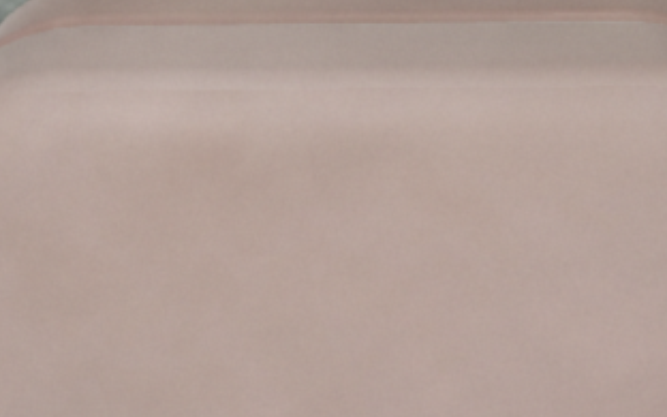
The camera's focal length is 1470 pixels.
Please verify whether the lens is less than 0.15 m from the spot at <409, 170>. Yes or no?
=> Yes
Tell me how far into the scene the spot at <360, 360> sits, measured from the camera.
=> 10.4 cm
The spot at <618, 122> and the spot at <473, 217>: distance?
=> 1.2 cm
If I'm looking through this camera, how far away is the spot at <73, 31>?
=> 10.7 cm
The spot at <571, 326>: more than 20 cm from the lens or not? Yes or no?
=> No
